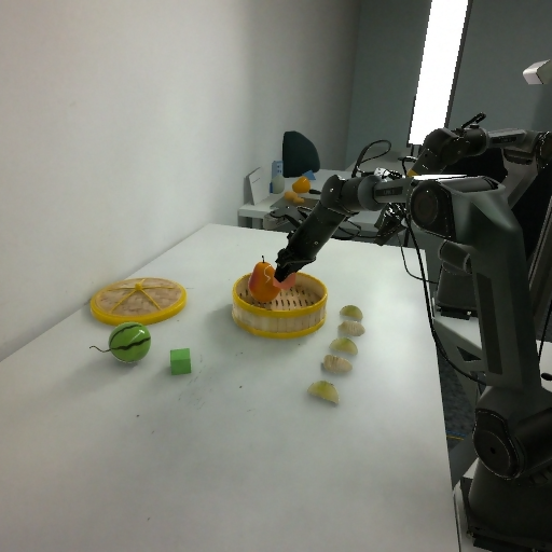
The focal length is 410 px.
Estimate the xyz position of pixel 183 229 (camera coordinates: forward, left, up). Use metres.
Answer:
(1.406, 0.312, 0.159)

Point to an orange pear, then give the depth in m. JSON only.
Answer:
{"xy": [259, 287], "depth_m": 0.938}

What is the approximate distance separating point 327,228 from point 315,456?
0.382 m

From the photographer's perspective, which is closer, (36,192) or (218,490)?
(218,490)

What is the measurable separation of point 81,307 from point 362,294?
691mm

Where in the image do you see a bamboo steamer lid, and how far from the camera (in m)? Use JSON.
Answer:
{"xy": [146, 311], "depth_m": 0.922}

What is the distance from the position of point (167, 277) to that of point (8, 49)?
23.74 inches

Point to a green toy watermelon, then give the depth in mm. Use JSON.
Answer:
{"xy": [133, 347], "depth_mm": 749}

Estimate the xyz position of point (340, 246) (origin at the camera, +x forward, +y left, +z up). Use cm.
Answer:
(140.8, -21.8, 10.1)

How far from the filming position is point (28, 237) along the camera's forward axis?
0.801 m

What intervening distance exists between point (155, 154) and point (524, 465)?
1100 mm

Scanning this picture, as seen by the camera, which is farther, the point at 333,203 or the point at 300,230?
the point at 300,230

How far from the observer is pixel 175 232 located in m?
1.352

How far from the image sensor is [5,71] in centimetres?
70.6

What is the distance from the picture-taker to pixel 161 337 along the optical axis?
867mm

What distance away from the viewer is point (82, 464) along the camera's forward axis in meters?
0.576

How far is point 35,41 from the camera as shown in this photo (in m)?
0.752

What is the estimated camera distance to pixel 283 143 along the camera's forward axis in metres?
2.425

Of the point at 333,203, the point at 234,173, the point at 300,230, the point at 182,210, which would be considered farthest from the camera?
the point at 234,173

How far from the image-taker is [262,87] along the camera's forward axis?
1.957m
